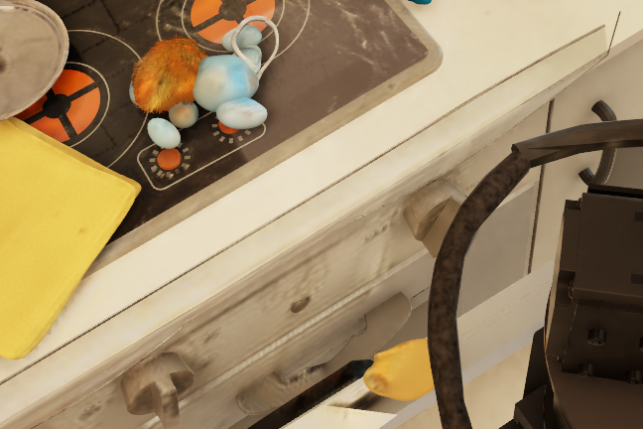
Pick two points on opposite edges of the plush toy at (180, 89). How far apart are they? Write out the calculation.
Real span ≈ 7.3 cm
Edges: (132, 102), (265, 67)
Span in the image = √((265 - 132)² + (102 - 67)²) = 138 px
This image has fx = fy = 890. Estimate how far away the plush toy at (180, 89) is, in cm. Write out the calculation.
Distance from the camera = focal length × real span / span in the image = 890 × 7.3 / 138 = 47.1 cm
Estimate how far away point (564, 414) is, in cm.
23.6
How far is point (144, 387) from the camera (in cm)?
46.4
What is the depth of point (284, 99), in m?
0.484
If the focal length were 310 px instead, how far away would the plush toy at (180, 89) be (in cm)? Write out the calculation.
Distance from the camera = focal length × real span / span in the image = 310 × 7.3 / 138 = 16.4 cm
